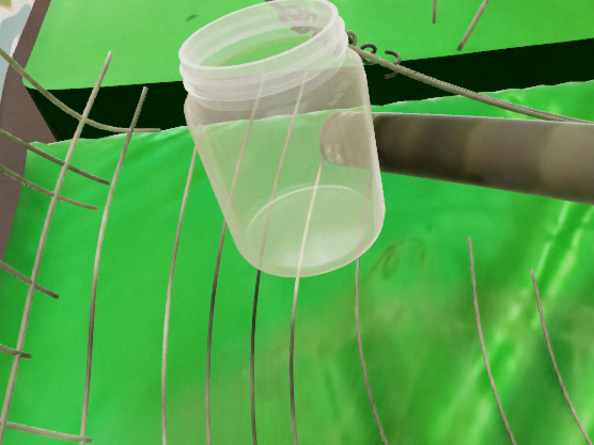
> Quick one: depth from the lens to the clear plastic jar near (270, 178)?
0.155 m
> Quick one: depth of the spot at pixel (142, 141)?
0.338 m
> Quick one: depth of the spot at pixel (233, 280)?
0.276 m
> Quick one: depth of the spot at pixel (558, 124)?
0.163 m
